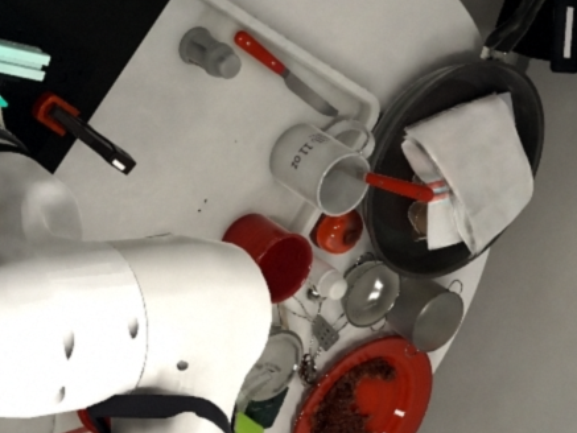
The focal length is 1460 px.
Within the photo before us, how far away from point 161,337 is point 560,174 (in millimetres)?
1343

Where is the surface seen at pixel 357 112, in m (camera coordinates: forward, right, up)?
(1.822, 0.086, 0.129)

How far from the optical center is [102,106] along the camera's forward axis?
62.27 inches

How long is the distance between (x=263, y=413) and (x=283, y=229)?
31.1cm

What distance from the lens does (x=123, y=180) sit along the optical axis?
1.64 metres

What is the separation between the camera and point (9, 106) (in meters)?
1.30

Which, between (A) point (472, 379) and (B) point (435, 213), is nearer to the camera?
(B) point (435, 213)

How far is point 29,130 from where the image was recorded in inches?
51.95

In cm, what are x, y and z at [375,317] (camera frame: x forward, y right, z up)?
(197.2, 11.8, -13.7)

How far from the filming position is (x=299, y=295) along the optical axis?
1.91m

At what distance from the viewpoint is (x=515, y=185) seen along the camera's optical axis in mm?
1940

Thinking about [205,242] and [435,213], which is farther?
[435,213]

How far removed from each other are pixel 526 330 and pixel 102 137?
3.490 ft

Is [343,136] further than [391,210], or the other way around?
[391,210]

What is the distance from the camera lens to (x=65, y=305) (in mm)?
905

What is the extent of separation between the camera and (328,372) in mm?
1978

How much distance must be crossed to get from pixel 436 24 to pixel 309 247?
1.113 feet
